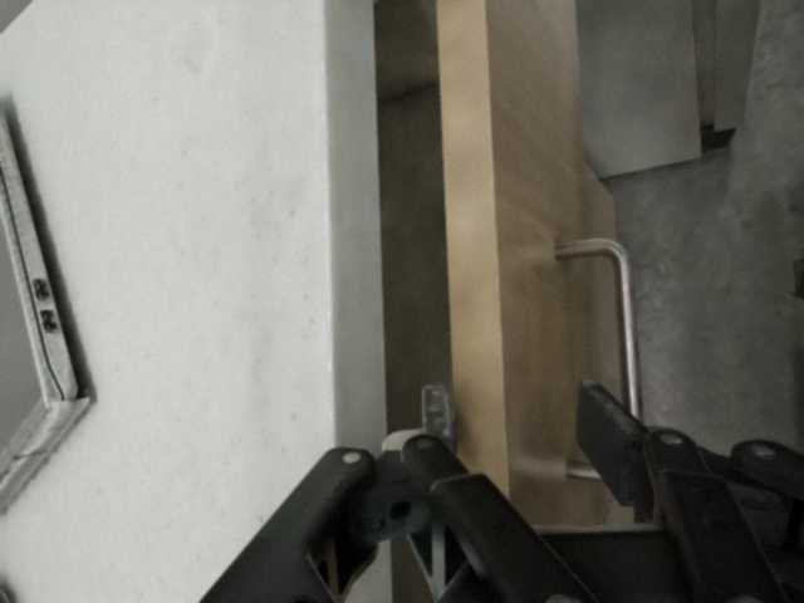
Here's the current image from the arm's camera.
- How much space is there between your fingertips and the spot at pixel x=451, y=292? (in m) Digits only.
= 0.046
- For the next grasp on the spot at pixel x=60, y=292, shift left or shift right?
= left
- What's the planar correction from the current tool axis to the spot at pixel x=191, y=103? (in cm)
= left by 12.6 and up by 11.1
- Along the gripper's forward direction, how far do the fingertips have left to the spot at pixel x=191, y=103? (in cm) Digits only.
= 4.7
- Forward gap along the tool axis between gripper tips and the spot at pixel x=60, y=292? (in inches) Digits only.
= 3.6
